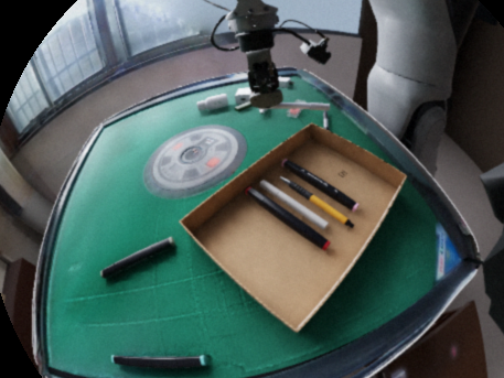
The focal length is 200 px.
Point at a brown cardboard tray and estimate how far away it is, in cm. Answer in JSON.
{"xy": [292, 293], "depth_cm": 23.4}
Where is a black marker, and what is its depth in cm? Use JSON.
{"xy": [160, 247], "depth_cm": 25.6}
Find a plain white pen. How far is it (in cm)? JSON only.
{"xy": [299, 207], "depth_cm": 29.5}
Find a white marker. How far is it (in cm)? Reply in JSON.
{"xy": [286, 105], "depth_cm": 34.9}
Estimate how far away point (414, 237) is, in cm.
27.6
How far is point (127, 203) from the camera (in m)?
0.322
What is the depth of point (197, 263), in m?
0.259
